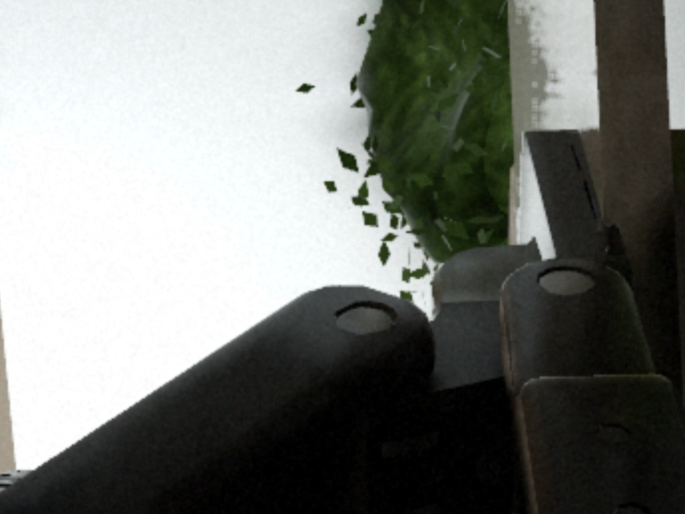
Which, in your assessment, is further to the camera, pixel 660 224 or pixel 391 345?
pixel 660 224

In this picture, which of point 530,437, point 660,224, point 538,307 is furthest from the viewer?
point 660,224

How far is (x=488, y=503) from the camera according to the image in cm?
12.4

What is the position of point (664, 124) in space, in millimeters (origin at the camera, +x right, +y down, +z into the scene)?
(34, -14, 147)

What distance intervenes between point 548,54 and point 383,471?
0.105 metres

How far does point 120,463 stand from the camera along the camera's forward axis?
101 millimetres

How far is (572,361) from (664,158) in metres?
0.043

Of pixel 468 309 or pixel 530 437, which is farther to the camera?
pixel 468 309

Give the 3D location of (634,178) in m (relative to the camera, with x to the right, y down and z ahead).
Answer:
(0.030, -0.008, 0.143)

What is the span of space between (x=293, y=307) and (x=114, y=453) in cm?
2.5

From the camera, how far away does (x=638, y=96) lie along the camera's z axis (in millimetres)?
144

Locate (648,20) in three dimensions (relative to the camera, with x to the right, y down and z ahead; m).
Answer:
(0.032, -0.025, 0.146)

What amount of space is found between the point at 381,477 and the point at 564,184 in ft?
0.149

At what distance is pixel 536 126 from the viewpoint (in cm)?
24.4

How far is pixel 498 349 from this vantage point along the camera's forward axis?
0.408 feet

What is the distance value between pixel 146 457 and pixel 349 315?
26 mm

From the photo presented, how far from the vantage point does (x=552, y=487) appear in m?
0.091

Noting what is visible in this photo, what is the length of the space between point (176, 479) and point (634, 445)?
3.2 centimetres

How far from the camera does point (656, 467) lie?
92mm

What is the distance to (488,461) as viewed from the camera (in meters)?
0.123

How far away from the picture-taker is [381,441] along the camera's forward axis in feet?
0.384

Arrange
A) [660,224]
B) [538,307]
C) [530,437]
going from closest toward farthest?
[530,437]
[538,307]
[660,224]

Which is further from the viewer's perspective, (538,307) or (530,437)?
(538,307)
